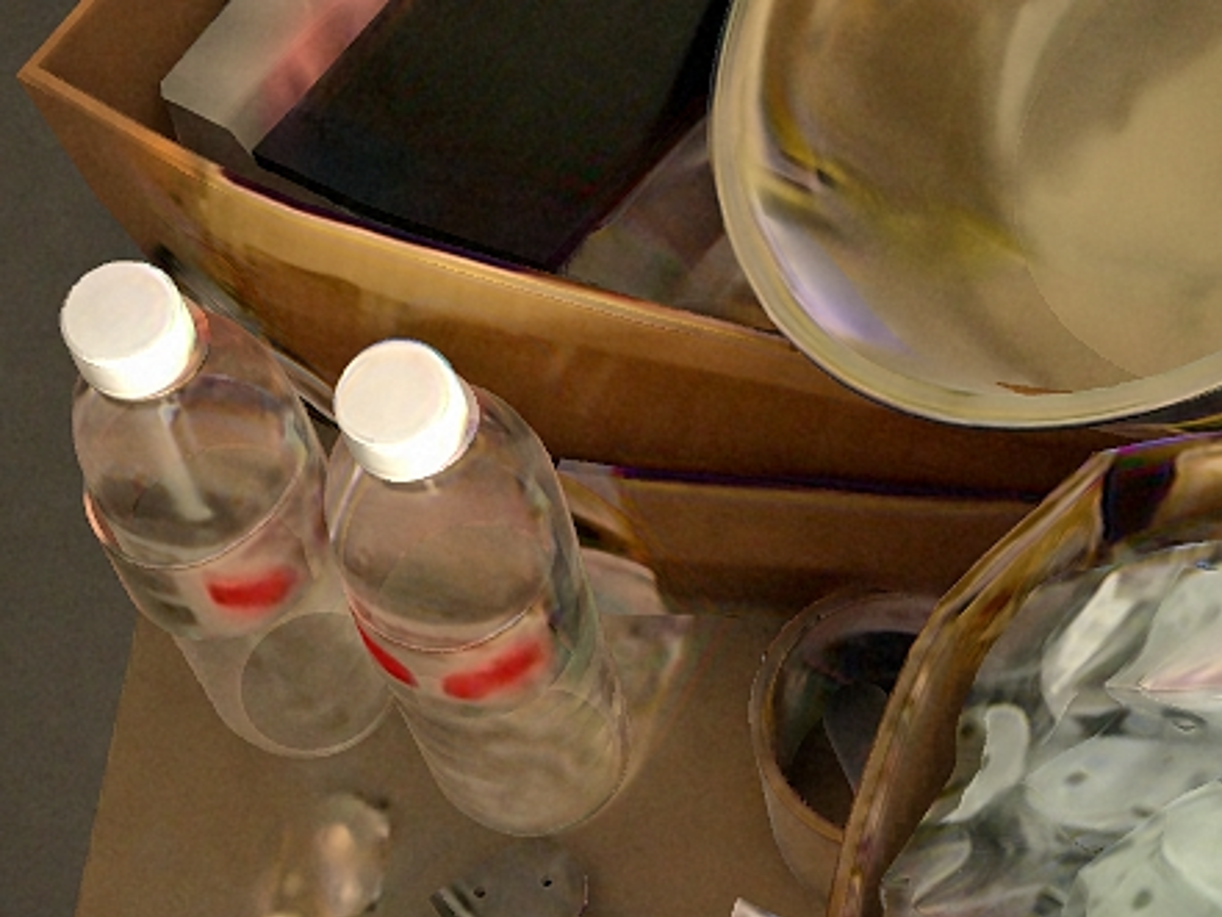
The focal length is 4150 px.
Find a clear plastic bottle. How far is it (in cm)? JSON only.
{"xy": [547, 702], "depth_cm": 113.7}
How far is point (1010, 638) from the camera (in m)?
0.977
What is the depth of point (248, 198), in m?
1.051
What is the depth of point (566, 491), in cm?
113.9
